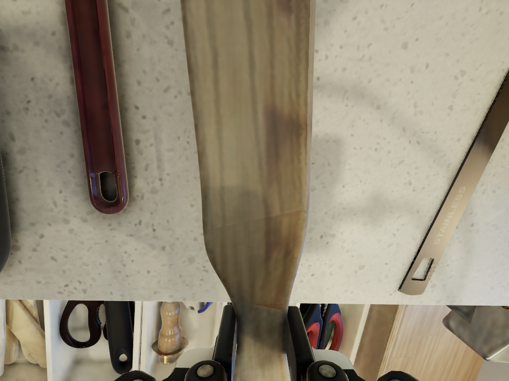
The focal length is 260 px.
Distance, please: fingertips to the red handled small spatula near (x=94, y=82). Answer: I'd put it at 14.4 cm.
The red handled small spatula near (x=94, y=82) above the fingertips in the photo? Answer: Yes.
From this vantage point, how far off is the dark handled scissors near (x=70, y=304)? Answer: Around 29.8 cm.
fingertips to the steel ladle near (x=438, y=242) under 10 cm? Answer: no
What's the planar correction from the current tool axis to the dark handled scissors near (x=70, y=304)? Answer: Move the gripper 21.5 cm to the left and 8.0 cm down.
